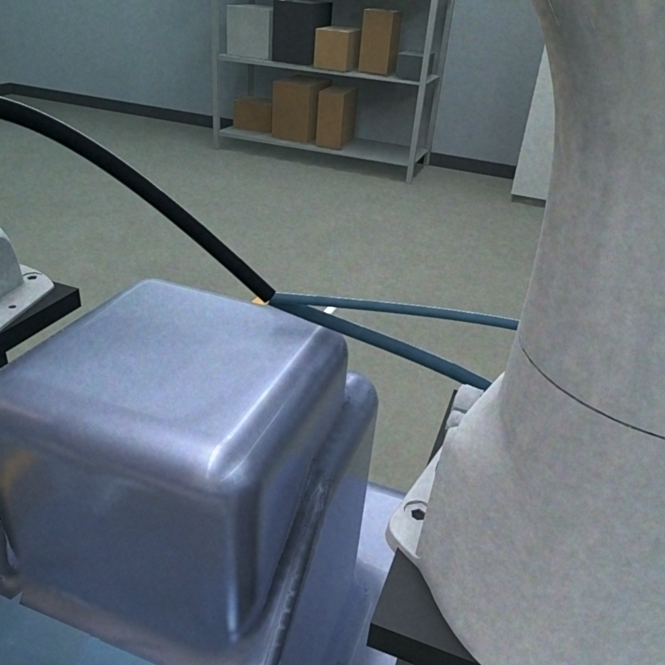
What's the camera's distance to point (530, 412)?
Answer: 23.5 centimeters
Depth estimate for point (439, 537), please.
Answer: 29.3 centimeters
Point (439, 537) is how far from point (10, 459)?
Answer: 28.0 centimeters
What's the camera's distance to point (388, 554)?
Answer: 77.7 centimeters
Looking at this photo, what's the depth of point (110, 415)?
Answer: 37.6 centimeters
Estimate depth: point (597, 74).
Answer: 17.5 centimeters
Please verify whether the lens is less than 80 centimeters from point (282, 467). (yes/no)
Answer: yes
